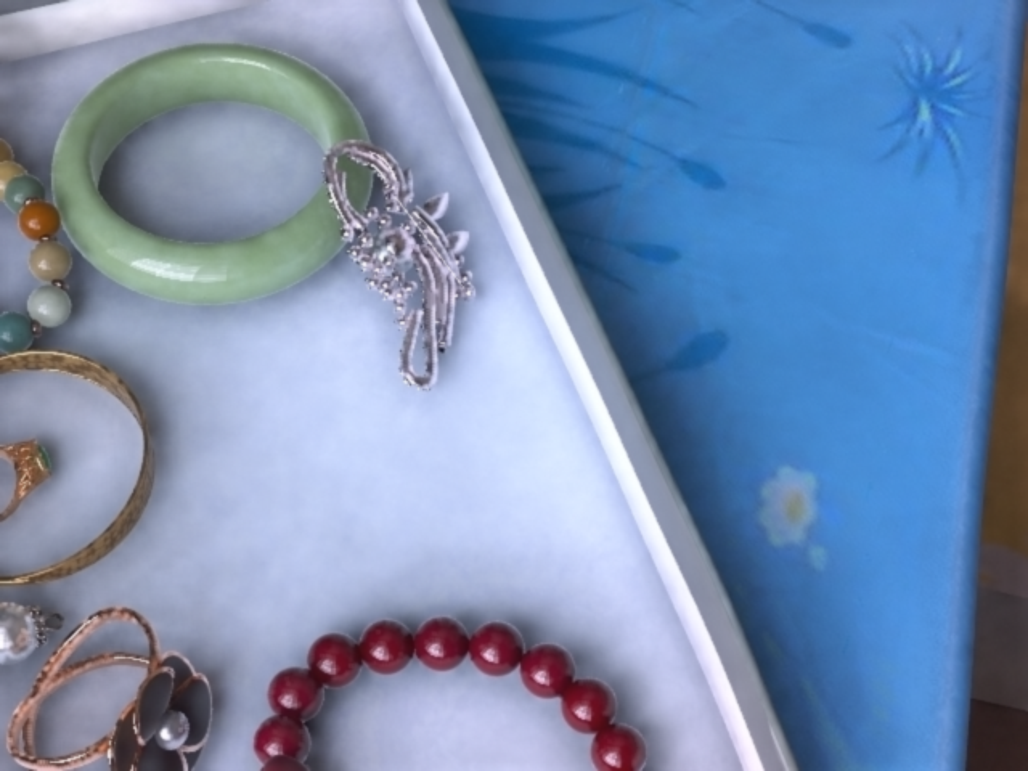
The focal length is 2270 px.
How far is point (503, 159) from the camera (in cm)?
56.5
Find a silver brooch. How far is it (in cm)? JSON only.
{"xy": [392, 259], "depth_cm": 55.9}
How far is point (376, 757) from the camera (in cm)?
49.7
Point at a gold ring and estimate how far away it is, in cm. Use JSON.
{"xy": [26, 460], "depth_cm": 52.9}
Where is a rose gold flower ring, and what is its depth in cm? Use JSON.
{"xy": [177, 739], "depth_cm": 47.7}
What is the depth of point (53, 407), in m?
0.547
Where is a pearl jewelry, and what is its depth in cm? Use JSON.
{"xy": [23, 628], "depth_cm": 49.9}
